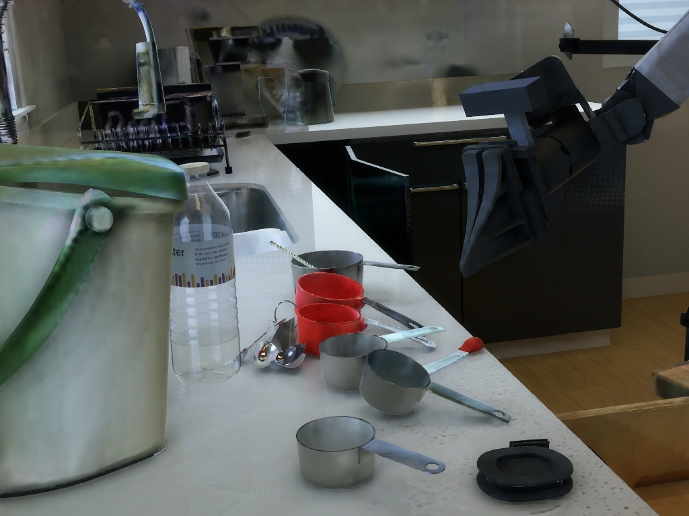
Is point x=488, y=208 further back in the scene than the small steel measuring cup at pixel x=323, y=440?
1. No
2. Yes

2. Yes

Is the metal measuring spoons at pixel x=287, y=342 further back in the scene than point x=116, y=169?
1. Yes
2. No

1. Yes

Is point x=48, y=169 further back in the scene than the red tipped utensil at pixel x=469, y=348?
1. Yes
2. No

2. No

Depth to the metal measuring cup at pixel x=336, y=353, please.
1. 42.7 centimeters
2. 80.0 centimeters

2. 80.0 centimeters

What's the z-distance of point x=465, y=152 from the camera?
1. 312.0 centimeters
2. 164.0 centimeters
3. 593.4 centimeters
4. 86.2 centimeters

4. 86.2 centimeters

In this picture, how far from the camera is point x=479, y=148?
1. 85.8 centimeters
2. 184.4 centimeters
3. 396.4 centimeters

1. 85.8 centimeters

